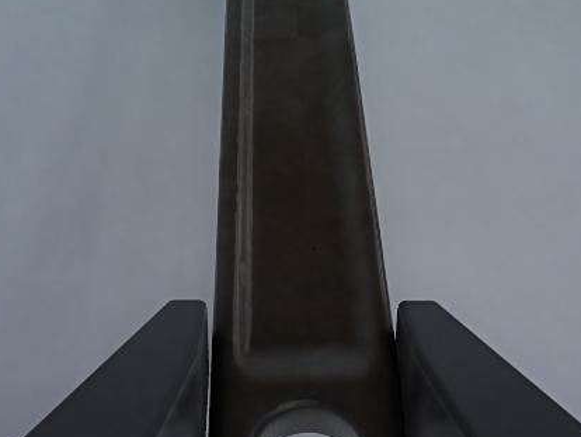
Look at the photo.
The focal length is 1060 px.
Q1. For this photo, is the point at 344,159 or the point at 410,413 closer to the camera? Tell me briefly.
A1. The point at 410,413, by the look of it.

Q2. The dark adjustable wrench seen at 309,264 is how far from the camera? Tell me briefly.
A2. I'd estimate 12.6 centimetres.

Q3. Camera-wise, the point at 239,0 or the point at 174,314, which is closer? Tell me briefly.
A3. It's the point at 174,314.

